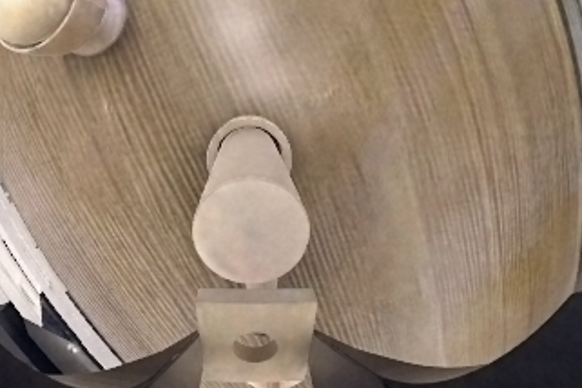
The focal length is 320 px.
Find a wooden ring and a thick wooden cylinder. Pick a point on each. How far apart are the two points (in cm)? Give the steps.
Wooden ring: pixel (252, 122), depth ≈ 14.4 cm
Thick wooden cylinder: pixel (249, 213), depth ≈ 7.5 cm
Offset across the image ≈ 3.3 cm
Depth offset = 14.4 - 7.5 = 6.9 cm
Total distance = √(offset across the image² + depth offset²) = √(3.3² + 6.9²) = 7.6 cm
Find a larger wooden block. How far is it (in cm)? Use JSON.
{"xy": [229, 358], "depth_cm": 11.3}
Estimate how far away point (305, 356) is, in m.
0.113
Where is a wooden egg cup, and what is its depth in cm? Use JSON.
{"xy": [95, 13], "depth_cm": 10.8}
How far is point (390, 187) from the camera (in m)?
0.168
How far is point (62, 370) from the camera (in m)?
0.218
